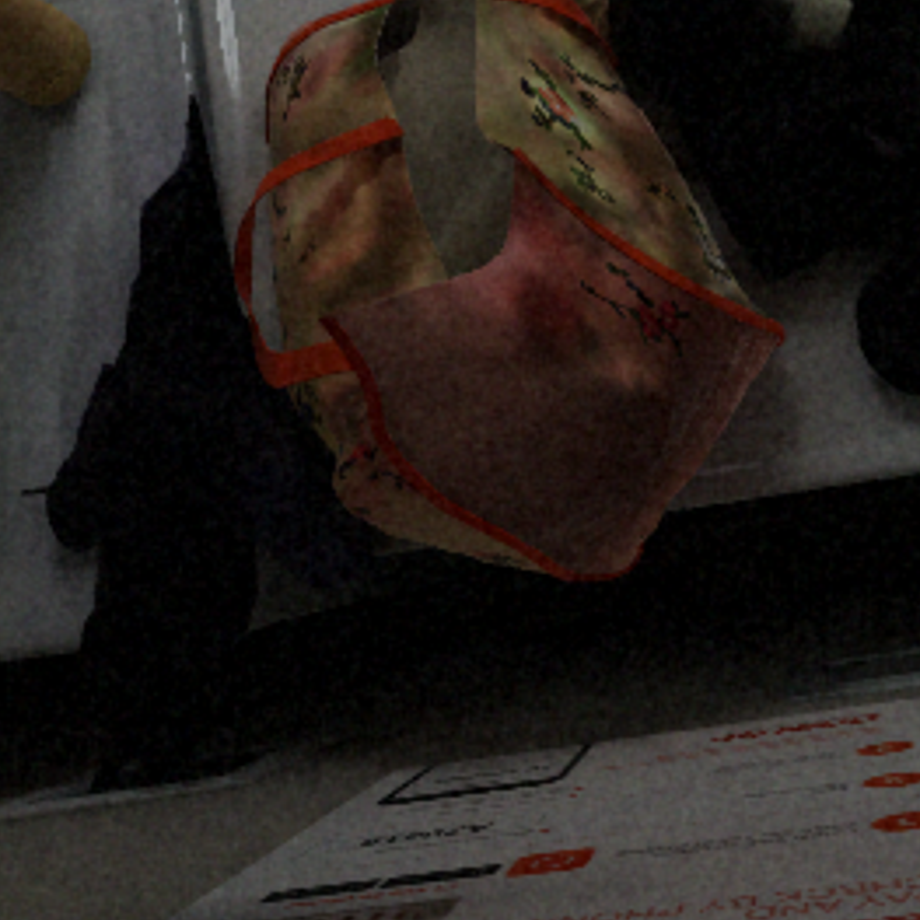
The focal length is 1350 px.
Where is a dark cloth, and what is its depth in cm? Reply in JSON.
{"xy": [792, 194], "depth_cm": 105.3}
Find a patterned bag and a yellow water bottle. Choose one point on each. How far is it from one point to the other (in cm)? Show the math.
Patterned bag: pixel (463, 439), depth: about 85.3 cm
Yellow water bottle: pixel (8, 36), depth: about 118.4 cm
Gap in the image plane: about 52.5 cm
Depth gap = 118.4 - 85.3 = 33.1 cm
Total distance = sqrt(gap in the image plane^2 + depth gap^2) = sqrt(52.5^2 + 33.1^2) = 62.1 cm
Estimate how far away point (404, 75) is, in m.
1.075
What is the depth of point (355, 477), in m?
0.910
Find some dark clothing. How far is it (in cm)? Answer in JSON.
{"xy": [176, 397], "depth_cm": 107.4}
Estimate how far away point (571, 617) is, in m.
2.293
